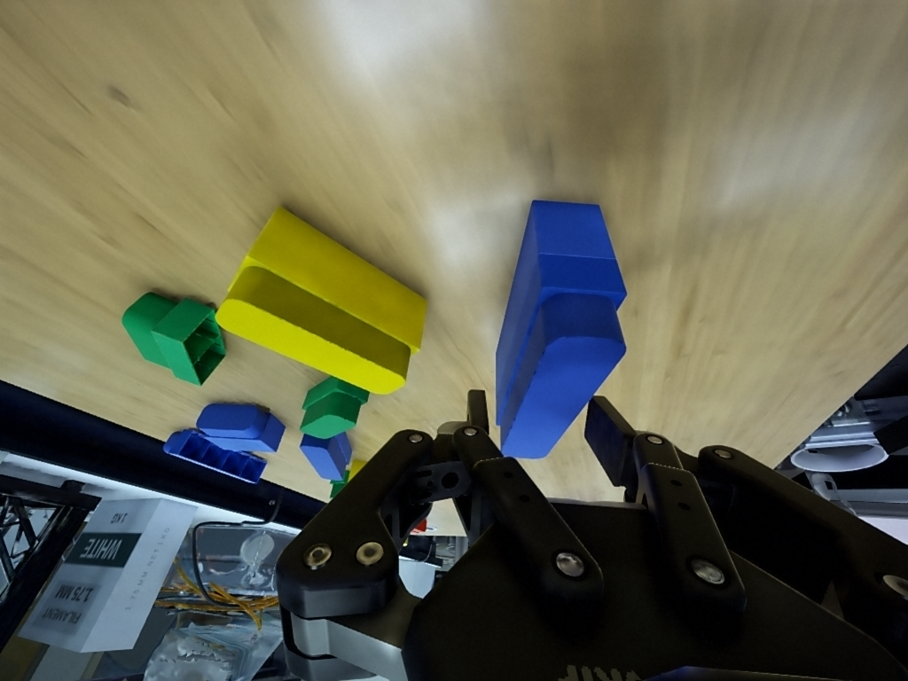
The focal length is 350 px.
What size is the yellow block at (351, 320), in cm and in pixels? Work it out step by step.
True span ~ 9.1 cm
Edges: (242, 262), (413, 353)
Span in the image = sqrt((413 - 242)**2 + (353 - 262)**2) = 194 px
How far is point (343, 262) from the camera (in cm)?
18.4
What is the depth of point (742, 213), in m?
0.16
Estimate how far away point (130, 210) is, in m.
0.18
